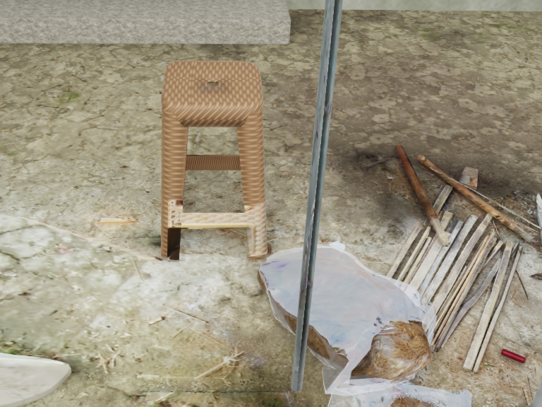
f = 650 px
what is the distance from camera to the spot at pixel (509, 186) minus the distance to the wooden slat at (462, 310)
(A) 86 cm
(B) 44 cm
B
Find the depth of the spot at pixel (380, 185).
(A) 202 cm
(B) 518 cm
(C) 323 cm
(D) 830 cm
A
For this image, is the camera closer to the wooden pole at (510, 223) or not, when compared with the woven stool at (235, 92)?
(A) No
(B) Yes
A
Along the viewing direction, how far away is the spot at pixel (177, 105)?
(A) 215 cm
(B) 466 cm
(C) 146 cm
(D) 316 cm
C
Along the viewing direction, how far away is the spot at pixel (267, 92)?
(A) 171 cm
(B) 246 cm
B
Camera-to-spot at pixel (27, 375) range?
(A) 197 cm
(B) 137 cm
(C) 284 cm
B
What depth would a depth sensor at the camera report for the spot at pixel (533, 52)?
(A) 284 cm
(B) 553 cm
A
